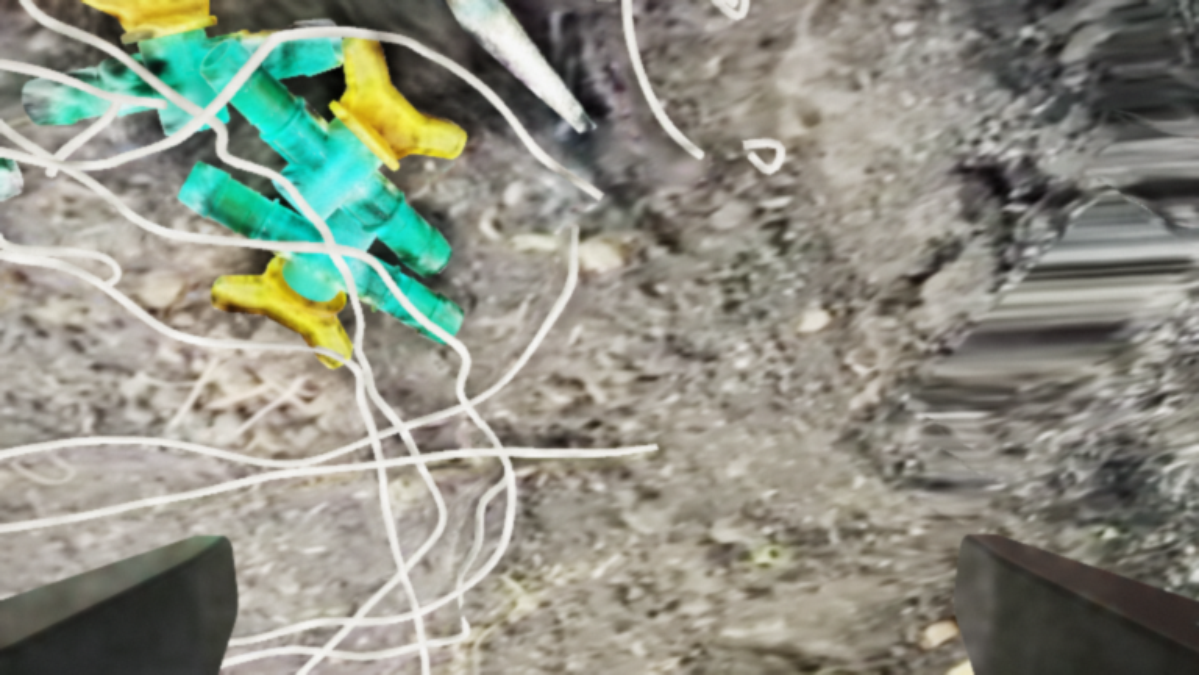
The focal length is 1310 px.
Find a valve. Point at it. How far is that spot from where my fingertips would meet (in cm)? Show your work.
Where the fingertips would meet: pixel (596, 561), depth ≈ 15.4 cm
Valve: pixel (350, 169), depth ≈ 40.0 cm
Ahead = object depth - fingertip depth = 40.0 - 15.4 = 24.6 cm
Right of the fingertips ≈ -7.6 cm
Down from the fingertips ≈ -7.8 cm
Straight-line distance = √(ahead² + right² + down²) = √(24.6² + (-7.6)² + (-7.8)²) = 26.9 cm
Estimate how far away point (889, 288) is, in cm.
42.4
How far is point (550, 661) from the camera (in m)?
0.55
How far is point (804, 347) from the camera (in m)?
0.44
